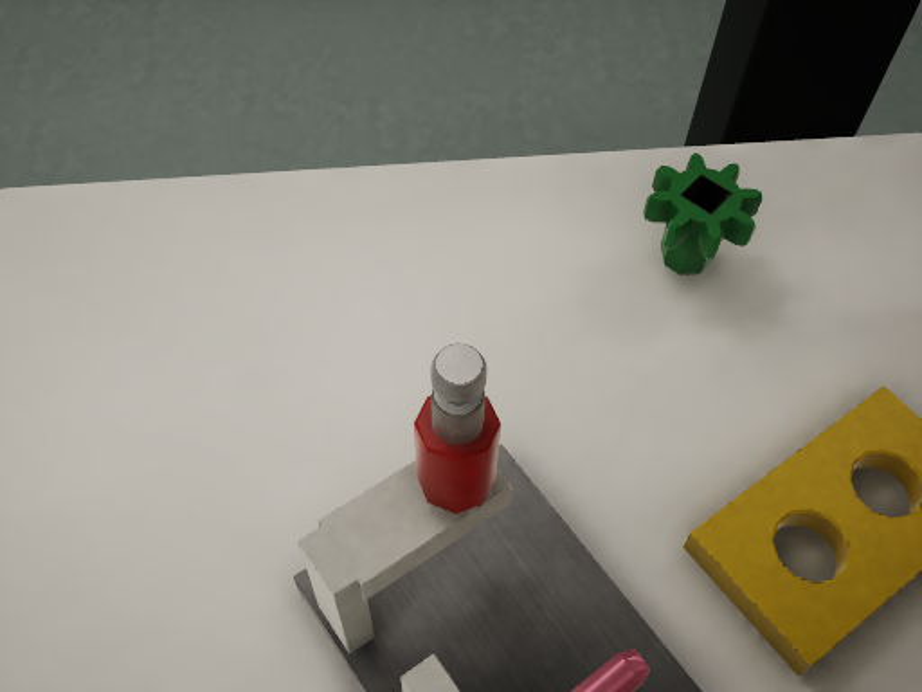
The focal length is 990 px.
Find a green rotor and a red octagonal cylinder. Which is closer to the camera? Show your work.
Green rotor: pixel (686, 245), depth ≈ 41.3 cm
Red octagonal cylinder: pixel (452, 422), depth ≈ 25.4 cm
Comparison: 25.4 < 41.3
Answer: red octagonal cylinder
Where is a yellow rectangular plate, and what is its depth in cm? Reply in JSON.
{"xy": [836, 602], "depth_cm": 33.9}
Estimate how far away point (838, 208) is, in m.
0.455
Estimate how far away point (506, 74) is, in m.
1.573
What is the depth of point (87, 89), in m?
1.541
